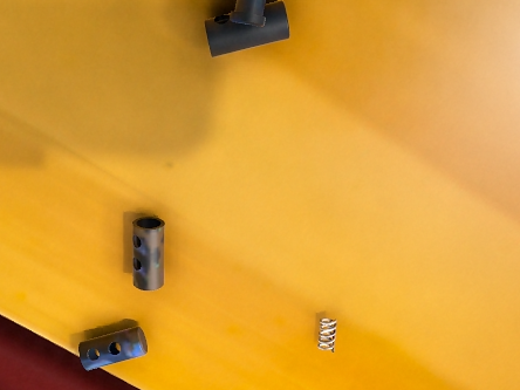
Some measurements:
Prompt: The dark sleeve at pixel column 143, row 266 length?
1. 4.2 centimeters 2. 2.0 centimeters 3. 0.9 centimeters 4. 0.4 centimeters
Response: 2

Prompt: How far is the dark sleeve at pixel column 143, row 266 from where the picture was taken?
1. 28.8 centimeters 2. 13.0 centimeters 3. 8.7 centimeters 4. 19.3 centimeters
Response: 4

